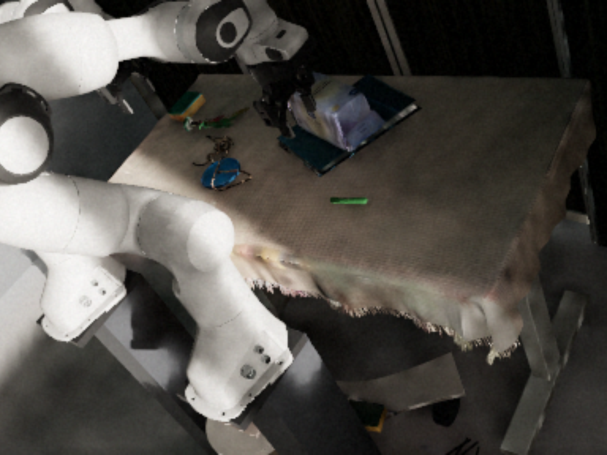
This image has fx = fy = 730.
The distance from the camera to the blue round disc seen at (225, 179) is 5.9 feet.
The image puts the kitchen sponge seen at (182, 108) at a depth of 6.9 feet.
The spot at (535, 203) has a depth from the camera of 4.5 feet.
In this image, the depth of the spot at (65, 368) is roughly 8.9 feet.
